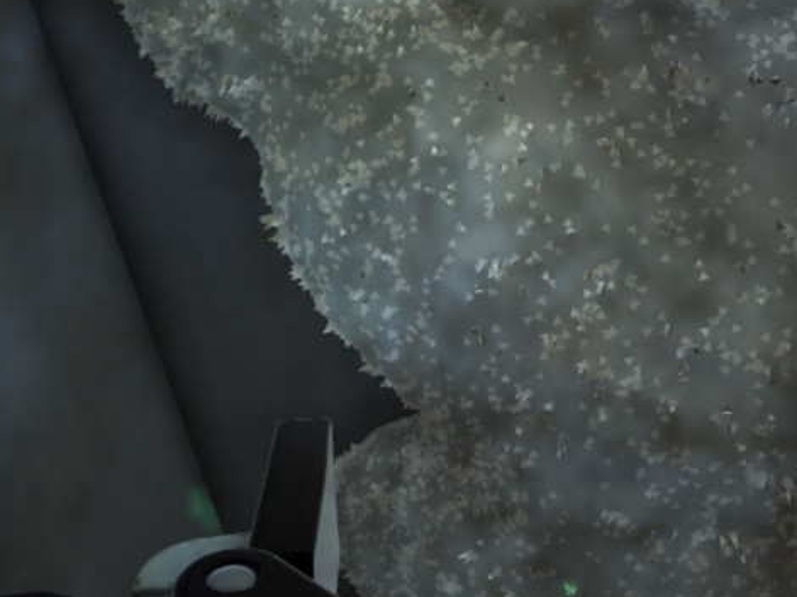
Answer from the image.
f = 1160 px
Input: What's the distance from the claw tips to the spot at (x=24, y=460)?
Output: Approx. 3.9 in.
